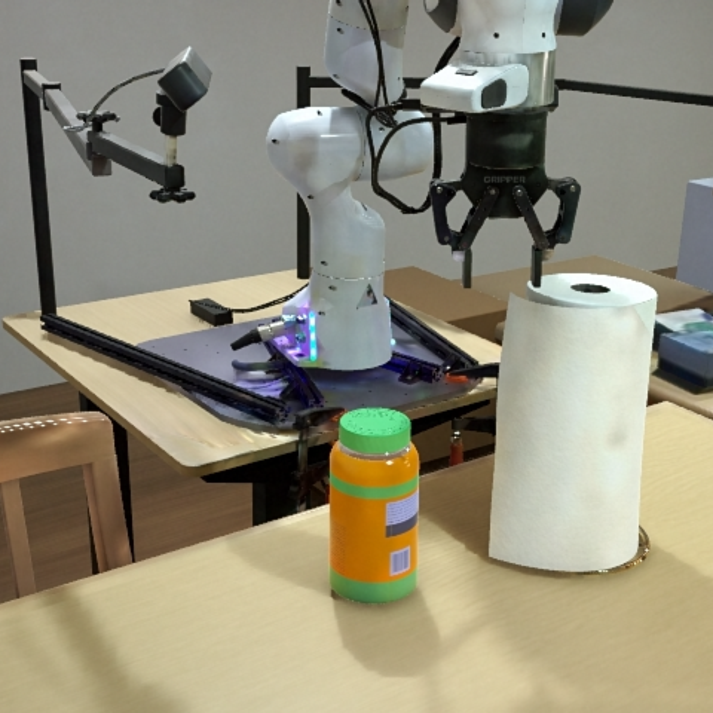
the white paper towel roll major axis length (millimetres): 319
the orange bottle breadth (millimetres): 87
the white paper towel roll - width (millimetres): 155
